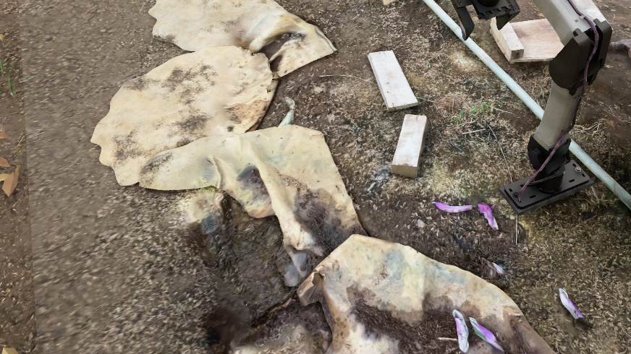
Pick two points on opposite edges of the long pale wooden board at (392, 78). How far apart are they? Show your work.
Real size ~ 8.7 cm
Opposite edges: (377, 85), (404, 74)
Size in the image = sqrt((404 - 377)**2 + (85 - 74)**2) = 29 px
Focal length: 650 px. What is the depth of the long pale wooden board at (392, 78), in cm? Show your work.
Depth = focal length * real size / size in the image = 650 * 8.7 / 29 = 195.0 cm
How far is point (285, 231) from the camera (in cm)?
149.2
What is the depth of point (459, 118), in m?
1.77
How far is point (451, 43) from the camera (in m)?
2.02
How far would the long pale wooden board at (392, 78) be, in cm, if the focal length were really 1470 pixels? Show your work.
Depth = focal length * real size / size in the image = 1470 * 8.7 / 29 = 441.0 cm
